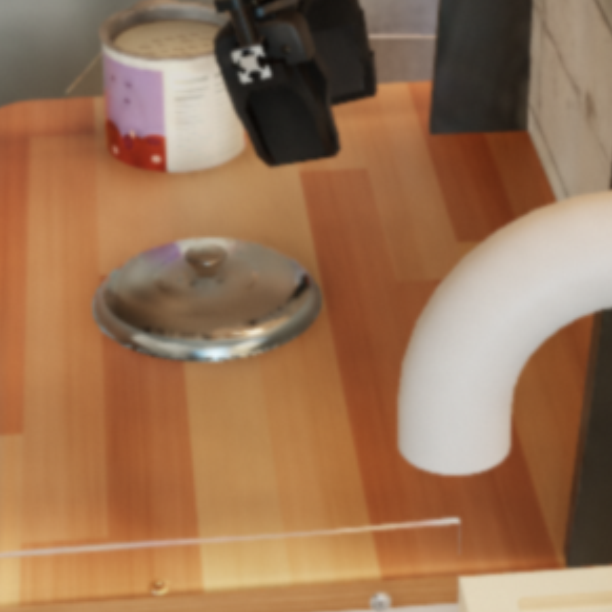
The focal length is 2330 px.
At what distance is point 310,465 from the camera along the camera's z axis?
830mm

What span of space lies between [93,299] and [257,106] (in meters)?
0.228

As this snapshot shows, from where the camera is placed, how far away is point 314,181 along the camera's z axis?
40.22 inches

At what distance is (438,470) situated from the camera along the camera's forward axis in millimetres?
539

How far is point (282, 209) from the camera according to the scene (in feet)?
3.280

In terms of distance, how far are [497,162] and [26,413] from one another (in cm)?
27.5

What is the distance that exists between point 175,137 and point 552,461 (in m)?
0.273

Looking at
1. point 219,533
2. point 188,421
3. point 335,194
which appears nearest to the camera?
point 219,533

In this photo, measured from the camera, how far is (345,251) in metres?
0.967

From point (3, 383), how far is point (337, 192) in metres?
0.199

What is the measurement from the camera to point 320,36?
76.9 centimetres

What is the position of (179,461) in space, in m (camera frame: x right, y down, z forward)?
(-0.045, 0.055, 0.833)

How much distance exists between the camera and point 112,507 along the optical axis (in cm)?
80.9

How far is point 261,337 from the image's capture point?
0.897m

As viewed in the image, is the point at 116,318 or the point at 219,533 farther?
the point at 116,318

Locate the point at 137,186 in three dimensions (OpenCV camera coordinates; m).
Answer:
(-0.073, -0.052, 1.020)

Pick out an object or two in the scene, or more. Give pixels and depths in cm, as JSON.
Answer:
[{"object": "silver pot lid", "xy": [226, 291], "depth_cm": 91.2}]
